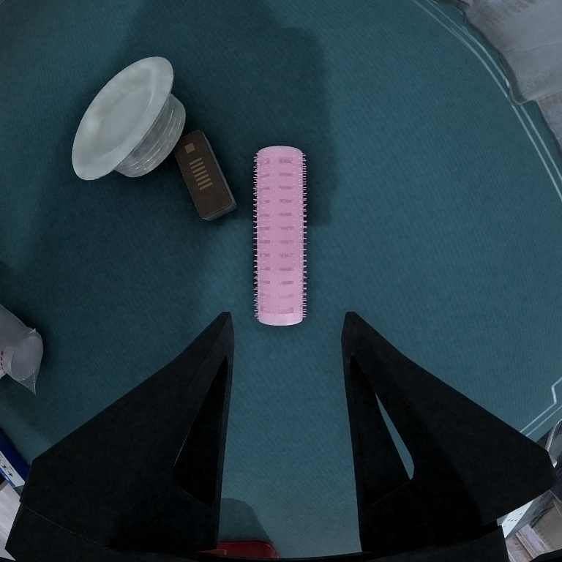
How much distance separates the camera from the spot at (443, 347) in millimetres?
141 mm

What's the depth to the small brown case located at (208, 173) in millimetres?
115 mm

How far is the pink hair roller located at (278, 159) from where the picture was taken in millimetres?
109 mm

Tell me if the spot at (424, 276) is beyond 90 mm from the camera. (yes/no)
Yes

